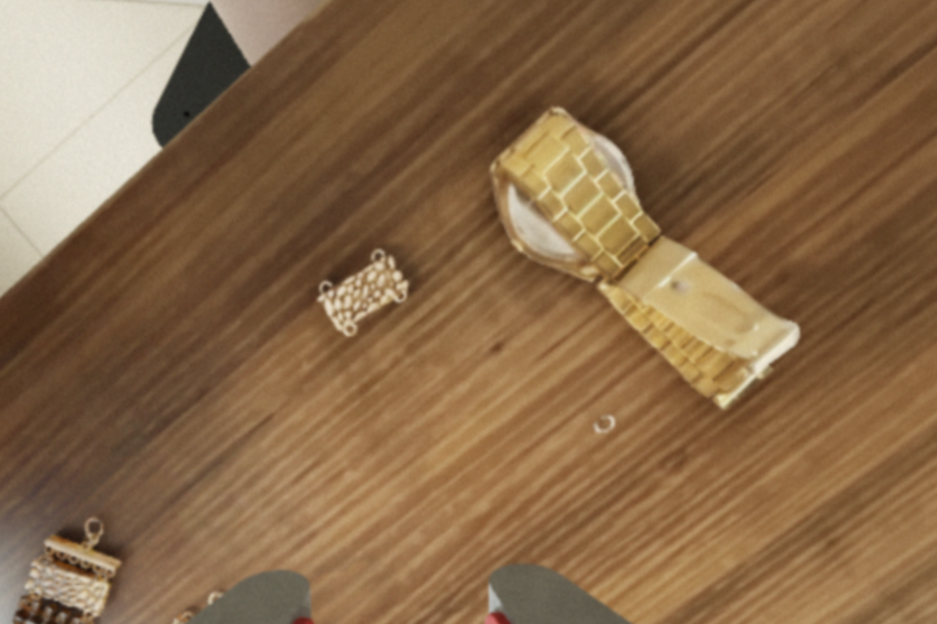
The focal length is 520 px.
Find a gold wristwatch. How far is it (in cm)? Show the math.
Position in the image: (553, 165)
Edges: (512, 143), (755, 384)
Apparent span = √((755 − 512)² + (384 − 143)²) = 342 px
Actual span ≈ 11.1 cm
Depth = focal length × actual span ÷ apparent span = 520 × 11.1 ÷ 342 = 16.9 cm
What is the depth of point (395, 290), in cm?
17.2
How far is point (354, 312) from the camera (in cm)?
17.3
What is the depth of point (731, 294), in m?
0.150
